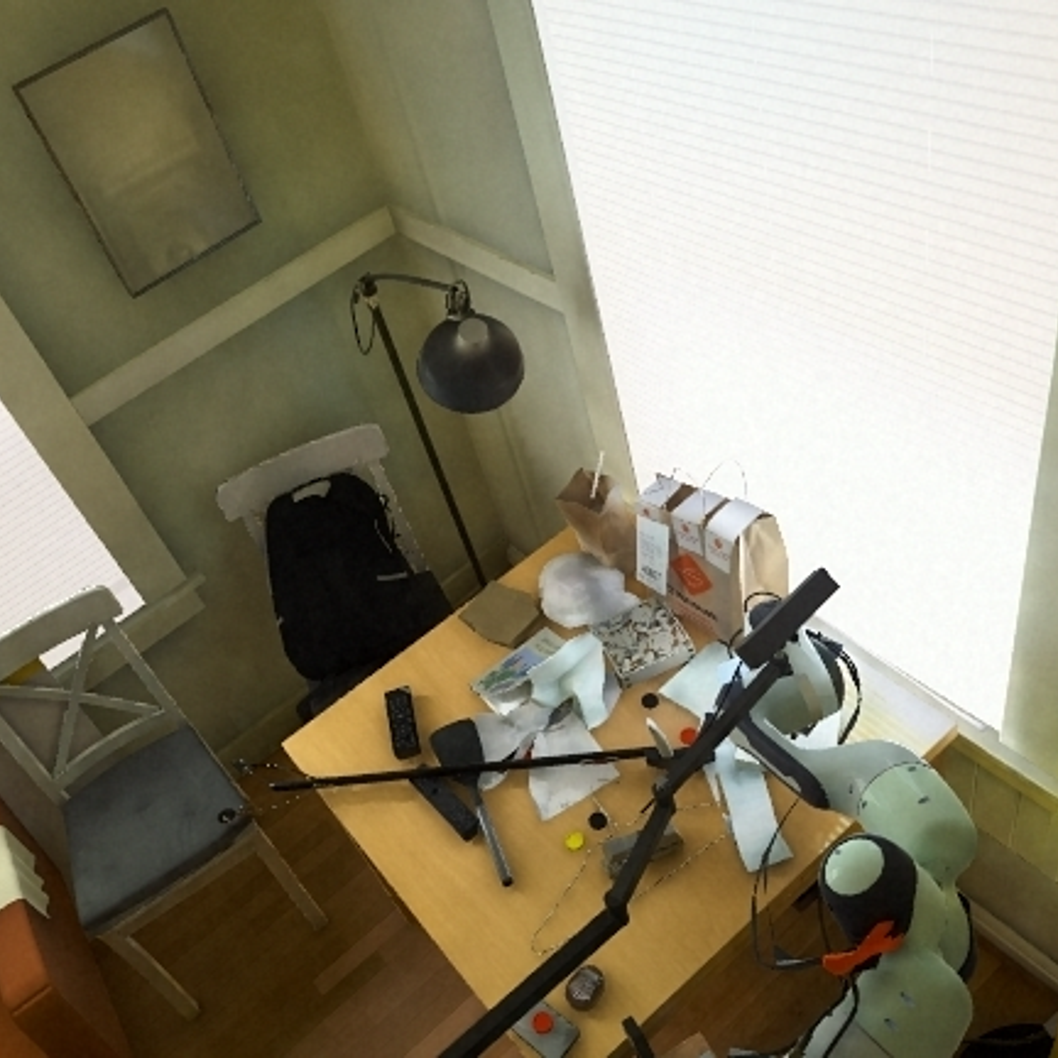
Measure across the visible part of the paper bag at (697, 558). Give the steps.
Actual span ≈ 28.6 cm
Edges: (637, 558), (788, 558)
Apparent span = 788 - 637 = 151 px
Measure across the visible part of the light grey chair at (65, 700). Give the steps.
Actual span ≈ 36.2 cm
Edges: (0, 740), (140, 656)
Apparent span = √((140 - 0)² + (740 - 656)²) = 163 px
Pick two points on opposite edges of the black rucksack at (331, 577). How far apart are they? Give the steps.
Actual span ≈ 45.6 cm
Edges: (295, 490), (367, 665)
Apparent span = √((367 - 295)² + (665 - 490)²) = 189 px
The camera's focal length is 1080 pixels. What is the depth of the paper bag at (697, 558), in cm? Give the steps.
Depth = focal length · actual span / apparent span = 1080 · 28.6 / 151 = 204.6 cm
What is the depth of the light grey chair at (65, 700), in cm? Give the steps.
Depth = focal length · actual span / apparent span = 1080 · 36.2 / 163 = 239.9 cm
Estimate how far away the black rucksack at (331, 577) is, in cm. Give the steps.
Depth = focal length · actual span / apparent span = 1080 · 45.6 / 189 = 260.6 cm
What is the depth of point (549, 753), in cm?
201.1
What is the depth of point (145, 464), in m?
2.536
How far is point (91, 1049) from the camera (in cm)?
215.5
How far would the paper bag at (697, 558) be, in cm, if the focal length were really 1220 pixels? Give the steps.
Depth = focal length · actual span / apparent span = 1220 · 28.6 / 151 = 231.1 cm
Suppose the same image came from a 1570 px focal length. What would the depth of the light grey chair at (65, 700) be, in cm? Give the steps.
Depth = focal length · actual span / apparent span = 1570 · 36.2 / 163 = 348.7 cm
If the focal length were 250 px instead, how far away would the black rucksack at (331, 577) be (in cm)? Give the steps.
Depth = focal length · actual span / apparent span = 250 · 45.6 / 189 = 60.3 cm
